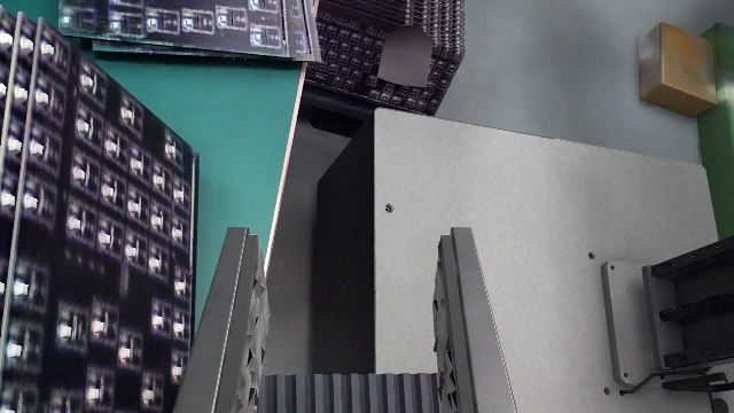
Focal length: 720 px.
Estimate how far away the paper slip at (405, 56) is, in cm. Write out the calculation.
Real span: about 9.6 cm
Opposite edges: (401, 84), (411, 25)
Apparent span = sqrt((411 - 401)^2 + (84 - 25)^2) = 60 px
Depth = focal length * real span / apparent span = 720 * 9.6 / 60 = 115.2 cm
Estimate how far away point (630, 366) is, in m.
0.96
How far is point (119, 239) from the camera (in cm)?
28.5
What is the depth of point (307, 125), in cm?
130.0
